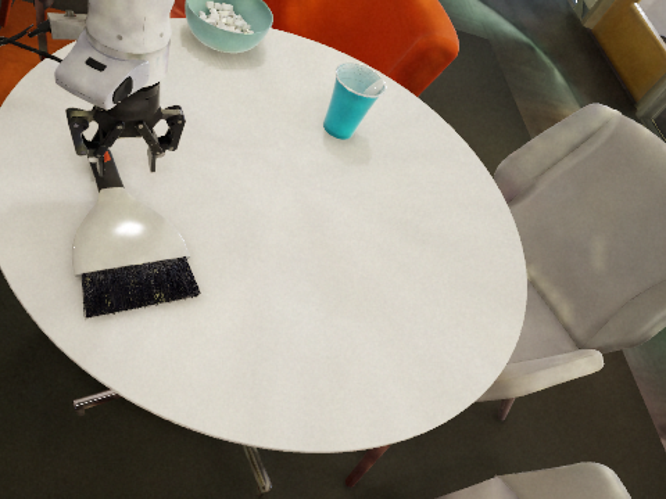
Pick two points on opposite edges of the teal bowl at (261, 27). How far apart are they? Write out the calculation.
Real span ≈ 16.6 cm
Edges: (188, 26), (271, 26)
Span in pixels = 271 - 188 = 83 px
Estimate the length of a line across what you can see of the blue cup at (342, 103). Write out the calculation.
Real span ≈ 13.5 cm
Edges: (324, 127), (369, 68)
Span in pixels = sqrt((369 - 324)^2 + (127 - 68)^2) = 74 px
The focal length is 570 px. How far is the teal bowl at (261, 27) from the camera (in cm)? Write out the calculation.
Depth = focal length * real span / span in pixels = 570 * 16.6 / 83 = 114.0 cm
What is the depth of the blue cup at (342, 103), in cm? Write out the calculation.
Depth = focal length * real span / span in pixels = 570 * 13.5 / 74 = 104.0 cm
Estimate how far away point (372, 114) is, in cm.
116.2
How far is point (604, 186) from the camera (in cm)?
136.6
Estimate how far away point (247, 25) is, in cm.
115.4
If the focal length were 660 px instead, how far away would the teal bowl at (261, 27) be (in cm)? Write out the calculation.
Depth = focal length * real span / span in pixels = 660 * 16.6 / 83 = 132.0 cm
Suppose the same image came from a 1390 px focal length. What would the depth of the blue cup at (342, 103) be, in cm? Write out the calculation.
Depth = focal length * real span / span in pixels = 1390 * 13.5 / 74 = 253.6 cm
